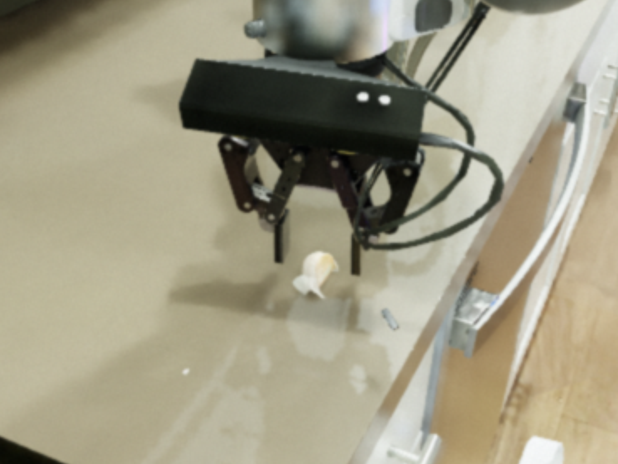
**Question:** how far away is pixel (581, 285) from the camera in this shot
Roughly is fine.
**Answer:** 214 centimeters

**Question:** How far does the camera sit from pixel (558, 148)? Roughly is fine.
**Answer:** 124 centimeters

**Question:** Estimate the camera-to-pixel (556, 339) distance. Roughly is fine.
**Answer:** 198 centimeters

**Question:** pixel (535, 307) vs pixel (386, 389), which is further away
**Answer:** Pixel (535, 307)

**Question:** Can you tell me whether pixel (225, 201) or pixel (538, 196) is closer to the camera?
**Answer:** Pixel (225, 201)

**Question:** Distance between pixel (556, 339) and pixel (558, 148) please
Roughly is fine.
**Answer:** 85 centimeters

